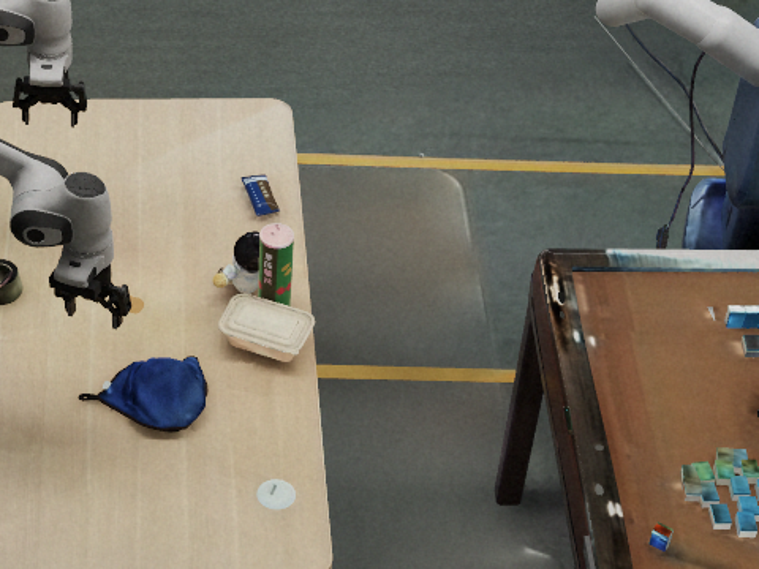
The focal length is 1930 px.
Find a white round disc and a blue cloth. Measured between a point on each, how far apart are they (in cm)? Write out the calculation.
White round disc: pixel (269, 493), depth ≈ 362.7 cm
Blue cloth: pixel (181, 384), depth ≈ 373.4 cm
Difference in the image plane ≈ 26.3 cm
Depth difference = 373.4 - 362.7 = 10.7 cm
Total distance = √(difference in the image plane² + depth difference²) = √(26.3² + 10.7²) = 28.4 cm
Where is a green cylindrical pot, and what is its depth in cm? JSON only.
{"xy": [3, 282], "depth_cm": 392.1}
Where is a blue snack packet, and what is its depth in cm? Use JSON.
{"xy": [264, 204], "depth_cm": 417.4}
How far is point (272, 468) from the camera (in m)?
3.673
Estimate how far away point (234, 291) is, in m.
4.016
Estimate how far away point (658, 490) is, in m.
3.621
